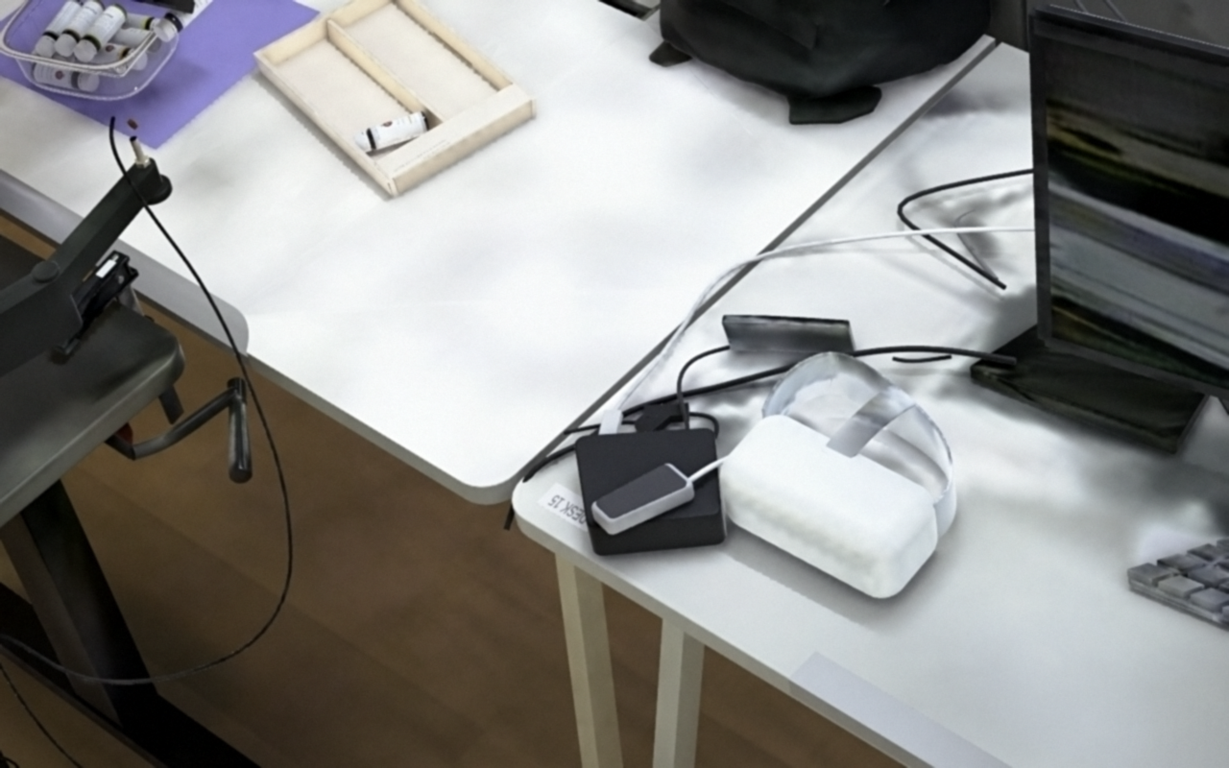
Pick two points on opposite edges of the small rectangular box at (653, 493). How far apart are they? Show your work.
Real size ≈ 8.6 cm
Opposite edges: (597, 522), (687, 477)
Size in pixels = √((687 - 597)² + (522 - 477)²) = 101 px
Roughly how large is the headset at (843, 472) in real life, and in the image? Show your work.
Real size ≈ 18.4 cm
Opposite edges: (762, 418), (940, 536)
Size in pixels = √((940 - 762)² + (536 - 418)²) = 214 px
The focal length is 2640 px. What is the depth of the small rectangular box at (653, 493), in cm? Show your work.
Depth = focal length · real size / size in pixels = 2640 · 8.6 / 101 = 224.8 cm
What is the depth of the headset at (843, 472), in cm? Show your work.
Depth = focal length · real size / size in pixels = 2640 · 18.4 / 214 = 227.0 cm
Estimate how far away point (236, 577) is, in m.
3.32
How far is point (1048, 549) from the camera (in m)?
2.23
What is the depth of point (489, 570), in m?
3.26
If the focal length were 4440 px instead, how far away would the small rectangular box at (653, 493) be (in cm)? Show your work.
Depth = focal length · real size / size in pixels = 4440 · 8.6 / 101 = 378.1 cm
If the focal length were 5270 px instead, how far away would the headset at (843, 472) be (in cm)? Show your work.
Depth = focal length · real size / size in pixels = 5270 · 18.4 / 214 = 453.1 cm
